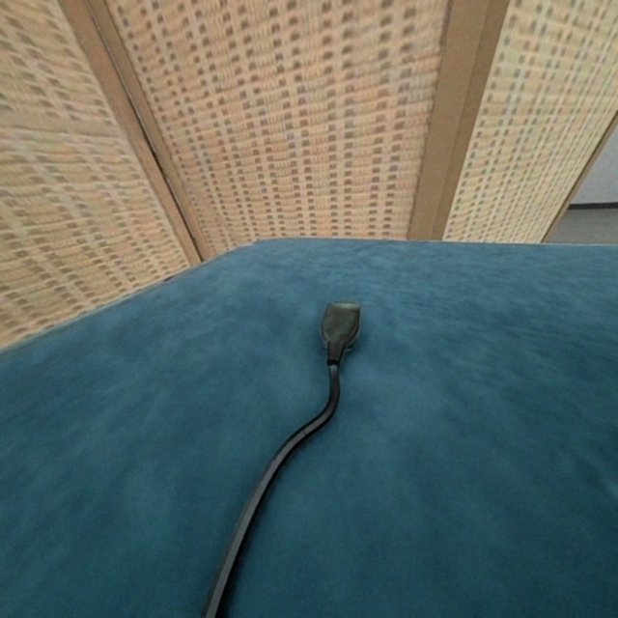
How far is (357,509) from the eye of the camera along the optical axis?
1.62 inches

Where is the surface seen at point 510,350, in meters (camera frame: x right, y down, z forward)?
(0.074, 0.015, 0.070)

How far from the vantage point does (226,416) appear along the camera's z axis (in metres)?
0.061

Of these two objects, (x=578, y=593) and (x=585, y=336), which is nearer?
(x=578, y=593)

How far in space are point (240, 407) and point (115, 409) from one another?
0.151 ft

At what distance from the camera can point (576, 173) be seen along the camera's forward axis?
0.420 meters

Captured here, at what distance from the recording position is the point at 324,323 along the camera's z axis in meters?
0.079

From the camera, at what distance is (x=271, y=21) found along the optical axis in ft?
0.751

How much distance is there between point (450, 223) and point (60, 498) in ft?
1.434

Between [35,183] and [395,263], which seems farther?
[35,183]

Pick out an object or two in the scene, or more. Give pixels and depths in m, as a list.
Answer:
- black keyboard cable [335,322]: 0.079 m

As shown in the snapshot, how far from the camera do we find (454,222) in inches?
12.39

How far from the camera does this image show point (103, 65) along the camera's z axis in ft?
0.965

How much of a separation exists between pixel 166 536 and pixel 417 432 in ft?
0.206

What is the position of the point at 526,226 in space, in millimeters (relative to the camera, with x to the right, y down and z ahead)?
(498, -189, 436)

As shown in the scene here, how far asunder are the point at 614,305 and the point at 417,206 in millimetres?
253

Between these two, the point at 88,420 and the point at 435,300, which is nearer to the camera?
the point at 88,420

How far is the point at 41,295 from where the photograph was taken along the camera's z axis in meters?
0.284
